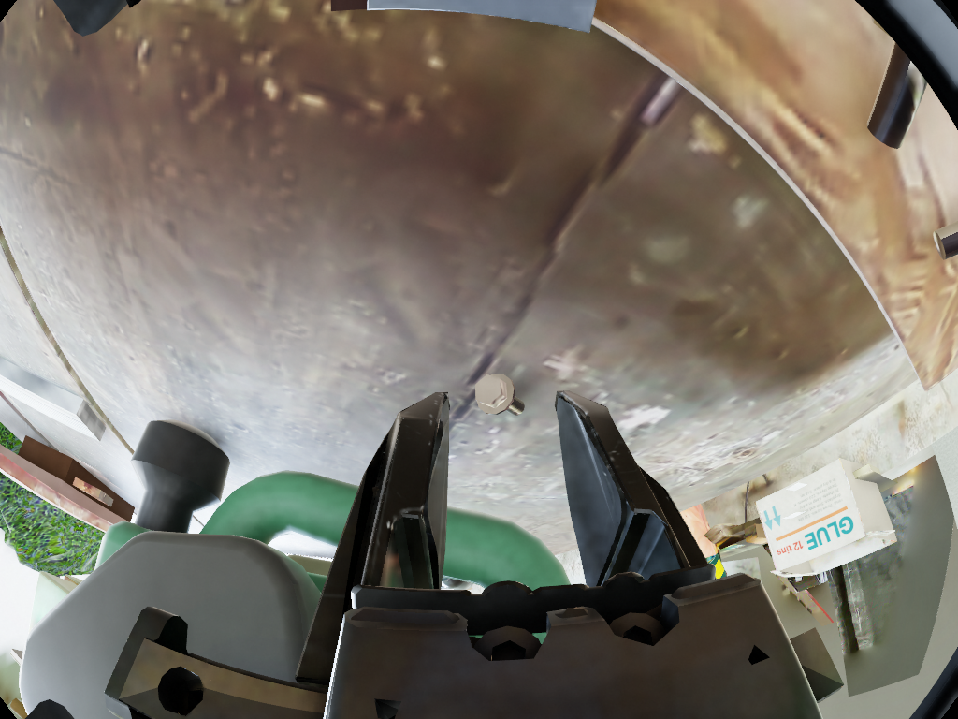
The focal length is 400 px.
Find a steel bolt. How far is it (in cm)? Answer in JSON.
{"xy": [497, 398], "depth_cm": 10.7}
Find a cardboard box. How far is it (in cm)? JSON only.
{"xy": [821, 520], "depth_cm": 60.8}
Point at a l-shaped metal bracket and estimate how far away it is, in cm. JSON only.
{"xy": [61, 405], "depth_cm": 14.5}
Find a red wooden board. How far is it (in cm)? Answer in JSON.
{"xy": [89, 516], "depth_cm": 27.7}
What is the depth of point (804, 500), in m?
0.678
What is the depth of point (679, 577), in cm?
3.4
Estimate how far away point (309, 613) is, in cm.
7.6
